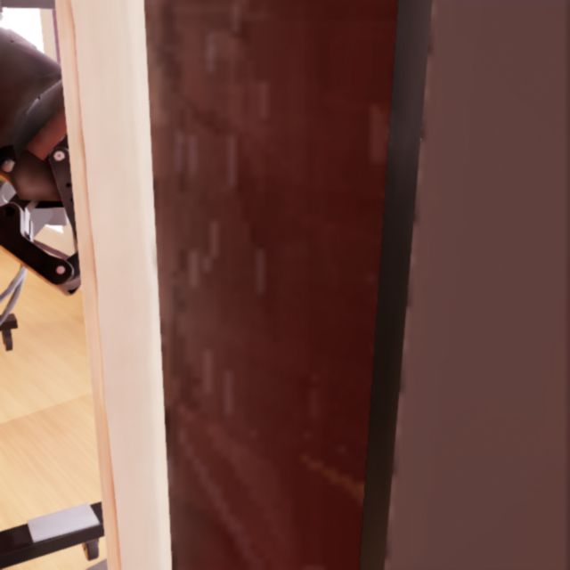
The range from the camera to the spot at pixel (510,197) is 0.465 m.
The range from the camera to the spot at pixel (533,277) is 0.523 m.
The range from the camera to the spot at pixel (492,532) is 0.602 m.
